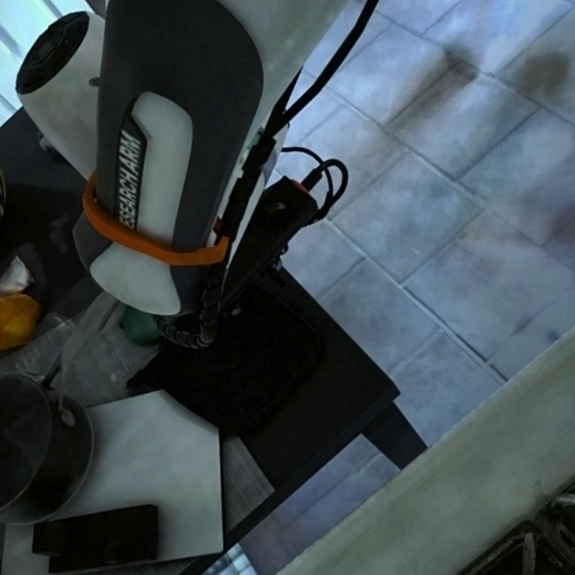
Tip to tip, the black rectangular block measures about 14 centimeters.
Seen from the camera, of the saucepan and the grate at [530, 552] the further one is the saucepan.
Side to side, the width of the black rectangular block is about 6 centimeters.
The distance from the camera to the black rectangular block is 64 centimeters.
